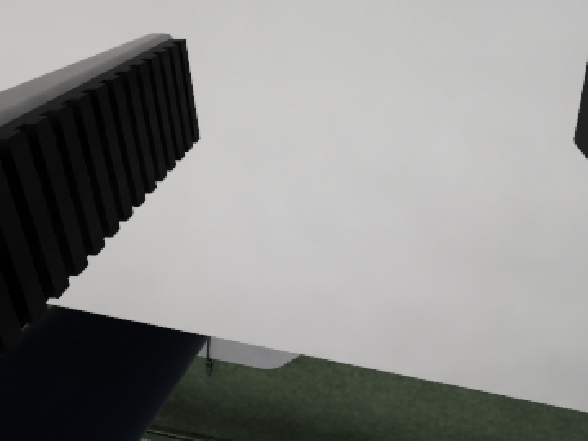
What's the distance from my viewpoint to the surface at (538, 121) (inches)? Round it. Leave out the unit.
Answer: 7
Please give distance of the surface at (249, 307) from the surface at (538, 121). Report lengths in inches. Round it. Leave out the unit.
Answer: 6
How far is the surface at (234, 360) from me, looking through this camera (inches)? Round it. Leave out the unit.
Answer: 42
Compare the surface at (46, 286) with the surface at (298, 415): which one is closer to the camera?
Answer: surface at (46, 286)
